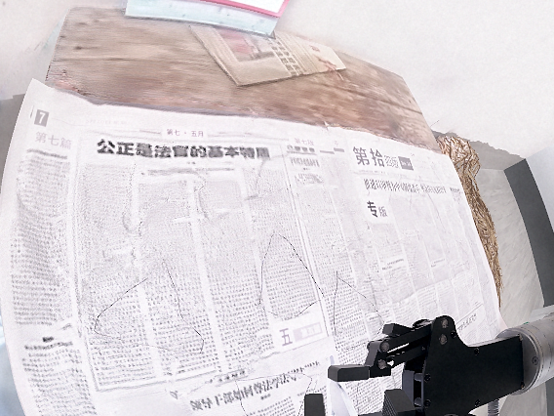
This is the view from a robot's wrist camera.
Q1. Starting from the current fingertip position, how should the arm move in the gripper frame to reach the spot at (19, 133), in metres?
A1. left by 0.274 m / up by 0.157 m / forward by 0.048 m

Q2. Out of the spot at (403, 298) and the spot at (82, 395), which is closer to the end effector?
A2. the spot at (82, 395)

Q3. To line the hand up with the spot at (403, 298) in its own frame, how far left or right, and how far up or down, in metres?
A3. right by 0.115 m / down by 0.015 m

